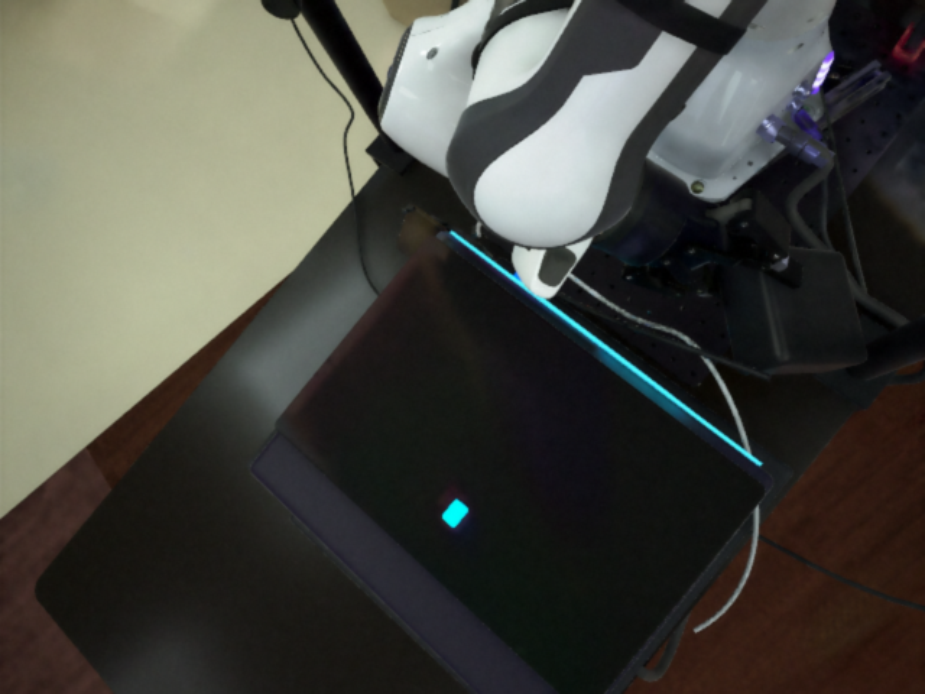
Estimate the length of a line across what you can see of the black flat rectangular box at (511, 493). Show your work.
Real size ≈ 37.0 cm
Edges: (332, 352), (669, 617)
Size in pixels = √((669 − 332)² + (617 − 352)²) = 429 px
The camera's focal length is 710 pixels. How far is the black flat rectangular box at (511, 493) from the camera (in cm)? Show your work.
Distance from the camera = focal length × real size ÷ size in pixels = 710 × 37.0 ÷ 429 = 61.2 cm
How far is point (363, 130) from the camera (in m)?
1.819
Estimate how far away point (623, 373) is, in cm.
62.3
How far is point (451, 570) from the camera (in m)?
0.612
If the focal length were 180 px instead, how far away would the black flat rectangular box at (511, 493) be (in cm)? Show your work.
Distance from the camera = focal length × real size ÷ size in pixels = 180 × 37.0 ÷ 429 = 15.5 cm
